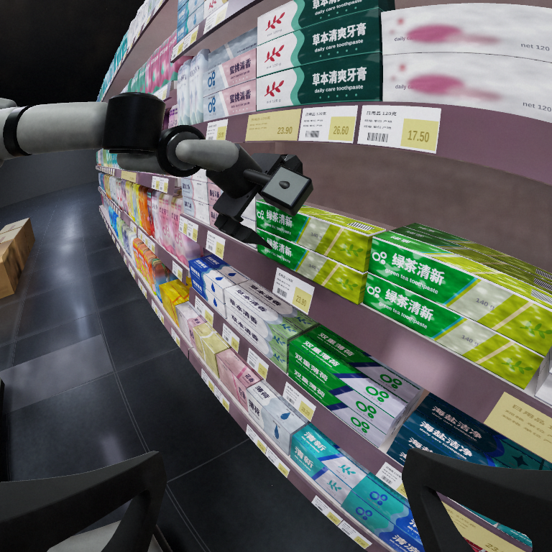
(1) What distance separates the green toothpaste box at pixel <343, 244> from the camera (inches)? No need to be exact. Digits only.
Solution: 13
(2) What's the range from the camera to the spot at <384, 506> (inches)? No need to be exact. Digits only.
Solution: 15
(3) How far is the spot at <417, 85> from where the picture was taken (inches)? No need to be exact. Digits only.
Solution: 8
